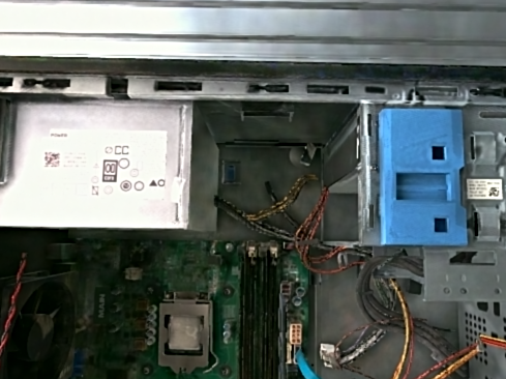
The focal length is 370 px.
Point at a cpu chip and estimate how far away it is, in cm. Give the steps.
Location: (180, 328)
Edge pixels: (184, 350), (185, 314)
Span in pixels = sqrt((185 - 184)^2 + (350 - 314)^2) = 36 px
True span: about 3.3 cm
Distance from the camera = focal length * true span / span in pixels = 370 * 3.3 / 36 = 33.9 cm
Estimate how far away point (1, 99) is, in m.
0.225
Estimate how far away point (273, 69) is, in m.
0.220
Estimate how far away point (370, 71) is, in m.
0.220
